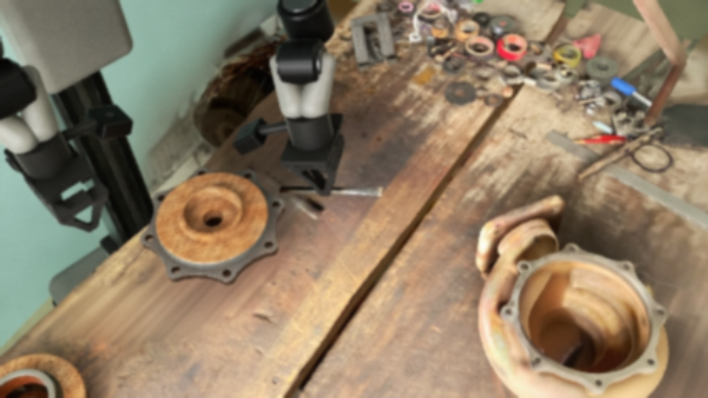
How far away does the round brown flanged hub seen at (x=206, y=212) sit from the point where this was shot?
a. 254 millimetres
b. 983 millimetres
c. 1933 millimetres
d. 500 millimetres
b.

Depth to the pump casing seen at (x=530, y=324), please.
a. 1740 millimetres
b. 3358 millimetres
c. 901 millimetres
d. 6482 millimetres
c.

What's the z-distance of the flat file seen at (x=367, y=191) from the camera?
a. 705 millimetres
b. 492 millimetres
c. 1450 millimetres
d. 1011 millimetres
d.

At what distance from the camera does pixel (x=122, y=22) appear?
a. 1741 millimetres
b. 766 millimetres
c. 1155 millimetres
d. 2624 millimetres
c.

